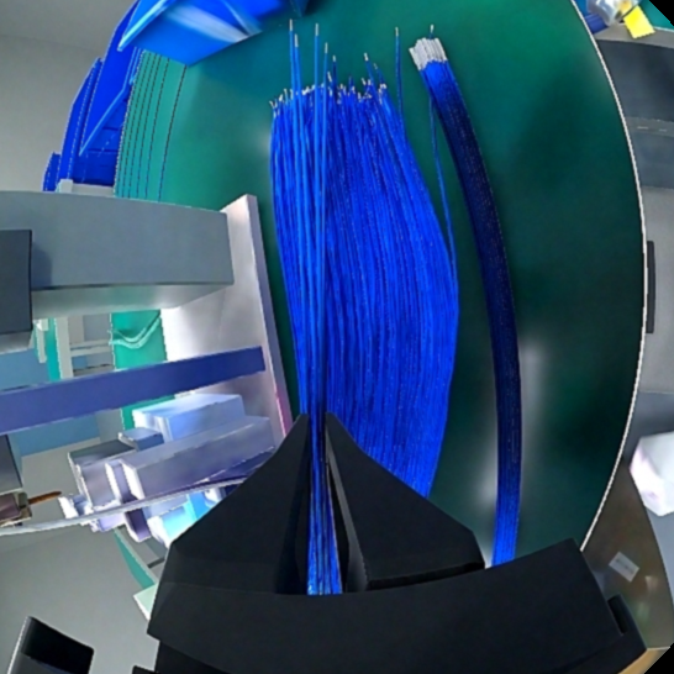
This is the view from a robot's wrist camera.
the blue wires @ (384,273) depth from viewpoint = 12.6 cm
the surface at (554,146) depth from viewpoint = 9.3 cm
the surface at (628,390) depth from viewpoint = 8.9 cm
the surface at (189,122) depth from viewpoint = 21.9 cm
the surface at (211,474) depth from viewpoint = 14.0 cm
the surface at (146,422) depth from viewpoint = 16.4 cm
